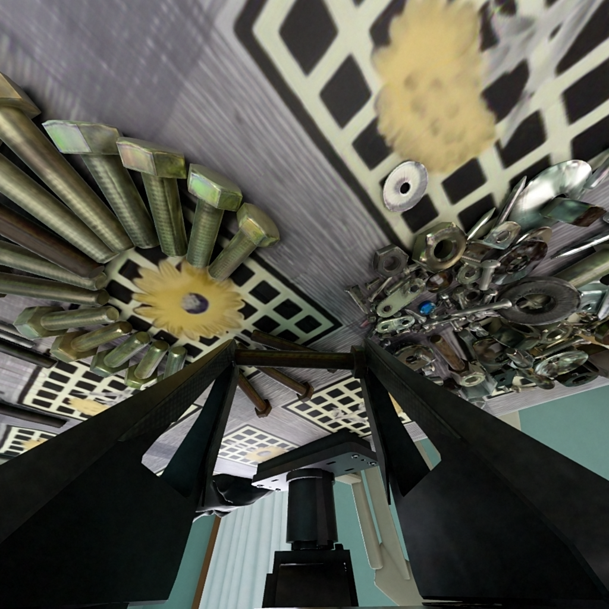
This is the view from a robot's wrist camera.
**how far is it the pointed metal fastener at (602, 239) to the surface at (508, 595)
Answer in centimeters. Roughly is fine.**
16cm

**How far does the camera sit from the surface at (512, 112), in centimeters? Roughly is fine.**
7cm

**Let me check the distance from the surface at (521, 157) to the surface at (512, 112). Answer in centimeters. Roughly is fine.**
2cm

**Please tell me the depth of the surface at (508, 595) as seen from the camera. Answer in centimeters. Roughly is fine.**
3cm

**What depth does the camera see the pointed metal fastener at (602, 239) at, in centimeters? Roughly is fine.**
9cm

